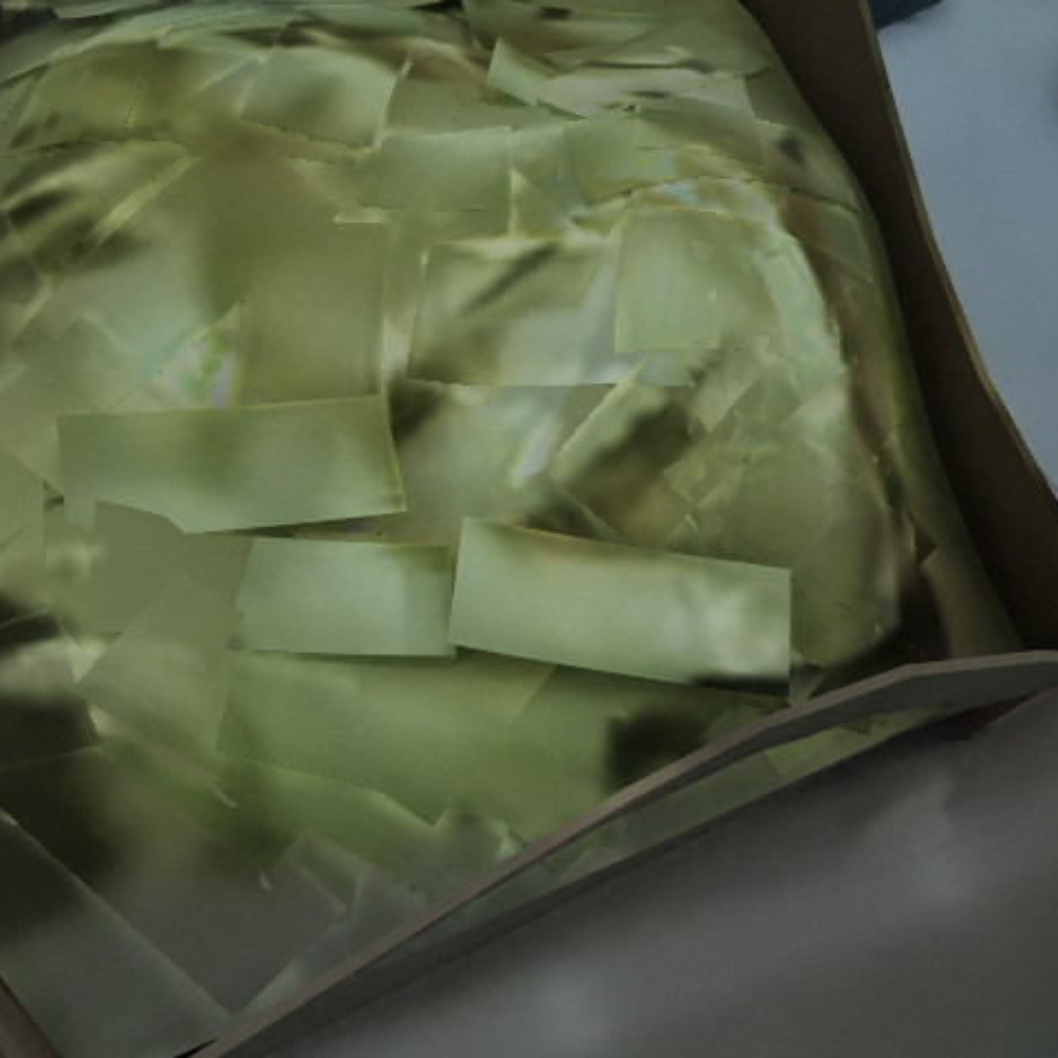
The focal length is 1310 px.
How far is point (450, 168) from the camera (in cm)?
20.5
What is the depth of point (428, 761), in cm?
16.7
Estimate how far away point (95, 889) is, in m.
0.152
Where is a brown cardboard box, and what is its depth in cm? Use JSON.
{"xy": [953, 384], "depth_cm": 20.6}
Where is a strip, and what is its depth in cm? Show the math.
Location: (702, 635)
Edge pixels: (454, 581), (789, 635)
Size in the image = √((789 − 454)² + (635 − 581)²) = 339 px
Physical size ≈ 4.5 cm
Distance = focal length × physical size / size in the image = 1310 × 4.5 / 339 = 17.4 cm
